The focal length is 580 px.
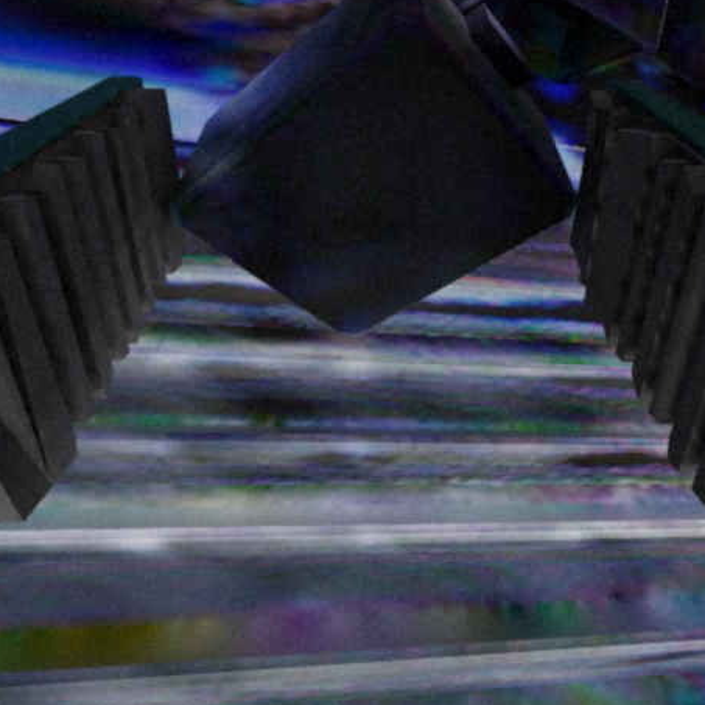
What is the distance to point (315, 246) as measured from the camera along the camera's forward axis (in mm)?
73

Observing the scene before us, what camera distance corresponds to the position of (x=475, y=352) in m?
0.140

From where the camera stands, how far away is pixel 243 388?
0.123 m

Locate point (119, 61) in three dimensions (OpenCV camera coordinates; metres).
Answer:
(-0.052, -0.066, 0.119)

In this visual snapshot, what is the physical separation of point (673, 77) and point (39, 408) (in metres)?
0.183

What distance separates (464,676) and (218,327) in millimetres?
77

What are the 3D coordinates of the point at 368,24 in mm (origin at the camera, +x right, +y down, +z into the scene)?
(2, -34, 52)

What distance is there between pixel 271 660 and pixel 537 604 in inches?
1.89

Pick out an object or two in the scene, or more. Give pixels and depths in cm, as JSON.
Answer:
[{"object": "black box", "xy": [414, 103], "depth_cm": 5.5}]

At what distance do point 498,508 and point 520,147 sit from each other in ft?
0.270

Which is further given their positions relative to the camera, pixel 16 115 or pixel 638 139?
pixel 16 115

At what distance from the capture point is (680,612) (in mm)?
119

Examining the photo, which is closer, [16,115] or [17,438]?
[17,438]

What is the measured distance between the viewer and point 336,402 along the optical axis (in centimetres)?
12.9

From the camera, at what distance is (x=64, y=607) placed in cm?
10.6

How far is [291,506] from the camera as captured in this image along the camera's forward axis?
118 mm

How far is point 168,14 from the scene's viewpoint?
0.128 m
